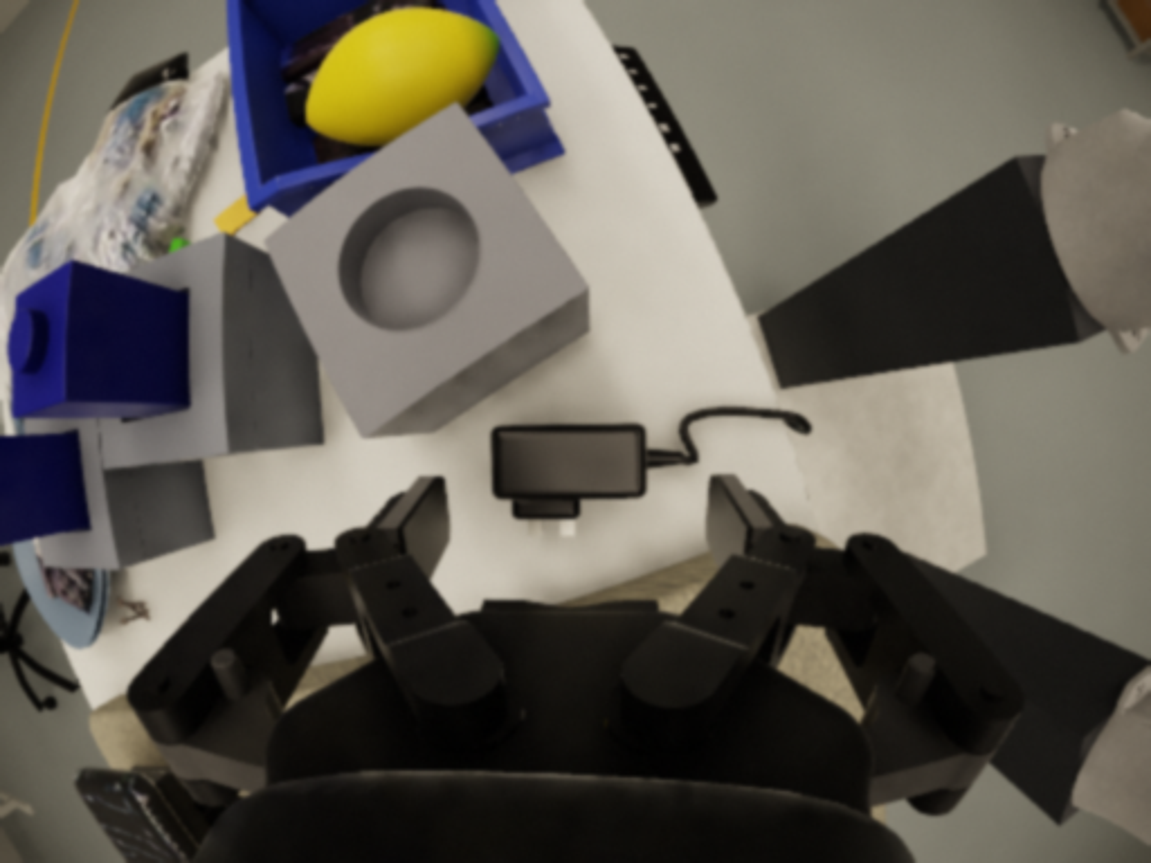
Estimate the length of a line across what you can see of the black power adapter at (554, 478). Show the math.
True size ~ 5.8 cm
Opposite edges: (492, 478), (646, 478)
Apparent size = 646 - 492 = 154 px
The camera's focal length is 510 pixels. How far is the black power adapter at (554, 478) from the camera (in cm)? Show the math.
Distance = focal length * true size / apparent size = 510 * 5.8 / 154 = 19.2 cm
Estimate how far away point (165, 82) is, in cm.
22.5
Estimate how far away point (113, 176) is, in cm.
22.0
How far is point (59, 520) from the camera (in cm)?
15.0
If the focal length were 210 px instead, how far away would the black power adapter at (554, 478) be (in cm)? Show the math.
Distance = focal length * true size / apparent size = 210 * 5.8 / 154 = 7.9 cm
